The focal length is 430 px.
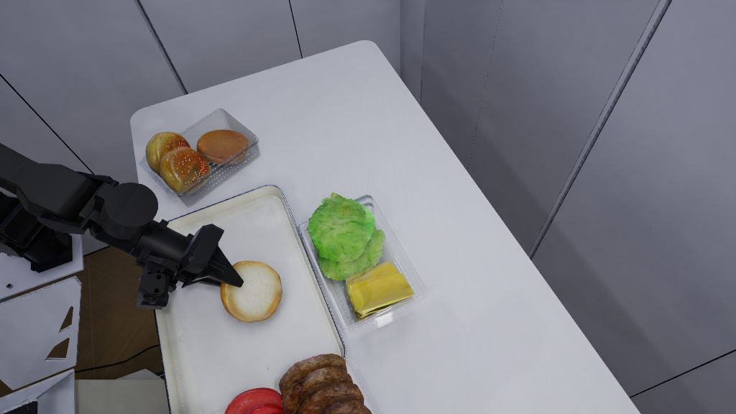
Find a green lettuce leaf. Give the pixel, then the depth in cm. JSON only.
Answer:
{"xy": [334, 241], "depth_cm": 71.3}

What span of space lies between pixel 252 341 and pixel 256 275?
0.101 meters

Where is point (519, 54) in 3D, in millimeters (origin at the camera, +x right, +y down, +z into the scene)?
(334, -337, 960)

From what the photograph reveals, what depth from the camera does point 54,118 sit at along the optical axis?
1.283 meters

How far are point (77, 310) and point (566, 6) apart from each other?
1.078m

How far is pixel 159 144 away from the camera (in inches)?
31.86

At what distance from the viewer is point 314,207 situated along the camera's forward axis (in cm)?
81.2

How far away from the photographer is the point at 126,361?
4.944 feet

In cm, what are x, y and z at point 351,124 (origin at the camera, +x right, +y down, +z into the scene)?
(-3.4, -17.5, 92.6)

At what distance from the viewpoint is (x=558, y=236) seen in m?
1.074

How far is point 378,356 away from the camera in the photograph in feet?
2.141

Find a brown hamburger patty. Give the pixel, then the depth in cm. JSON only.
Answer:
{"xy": [336, 376], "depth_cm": 56.7}

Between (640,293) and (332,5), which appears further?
(332,5)

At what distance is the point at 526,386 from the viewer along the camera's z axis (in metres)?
0.617

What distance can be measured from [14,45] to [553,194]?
4.562 feet

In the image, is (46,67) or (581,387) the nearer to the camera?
(581,387)

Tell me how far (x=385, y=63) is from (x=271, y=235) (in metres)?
0.513

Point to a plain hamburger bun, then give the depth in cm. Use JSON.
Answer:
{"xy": [245, 305], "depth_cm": 65.8}

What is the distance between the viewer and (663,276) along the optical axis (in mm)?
797

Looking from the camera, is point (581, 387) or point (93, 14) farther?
point (93, 14)
